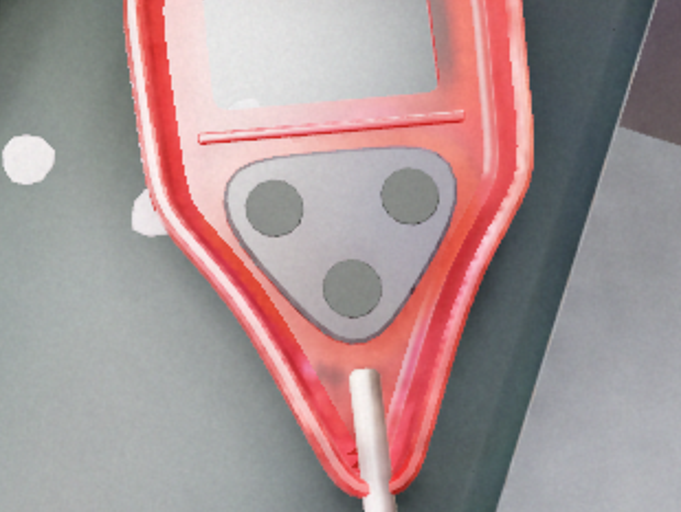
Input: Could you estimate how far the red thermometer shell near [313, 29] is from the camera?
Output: Approximately 18.6 cm
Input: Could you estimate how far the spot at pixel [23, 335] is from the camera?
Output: Approximately 17.9 cm
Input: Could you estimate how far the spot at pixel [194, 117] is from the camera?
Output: Approximately 18.1 cm
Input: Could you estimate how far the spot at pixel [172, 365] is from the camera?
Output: Approximately 17.9 cm
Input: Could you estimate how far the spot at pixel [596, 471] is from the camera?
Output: Approximately 94.8 cm
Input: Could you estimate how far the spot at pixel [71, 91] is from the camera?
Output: Approximately 18.7 cm
